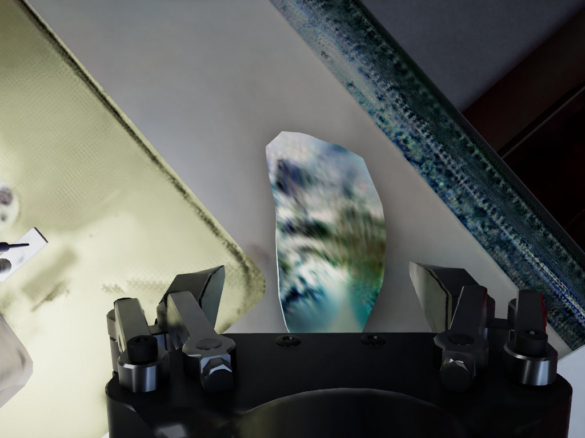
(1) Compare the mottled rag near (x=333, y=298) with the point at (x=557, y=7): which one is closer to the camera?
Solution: mottled rag near (x=333, y=298)
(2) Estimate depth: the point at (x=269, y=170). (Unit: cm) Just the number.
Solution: 25.4
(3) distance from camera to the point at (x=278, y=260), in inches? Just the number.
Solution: 10.4
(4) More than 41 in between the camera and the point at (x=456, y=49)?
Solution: no
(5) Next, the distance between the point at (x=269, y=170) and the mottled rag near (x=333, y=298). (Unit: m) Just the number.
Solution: 0.061
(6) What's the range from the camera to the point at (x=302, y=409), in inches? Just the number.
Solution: 3.5
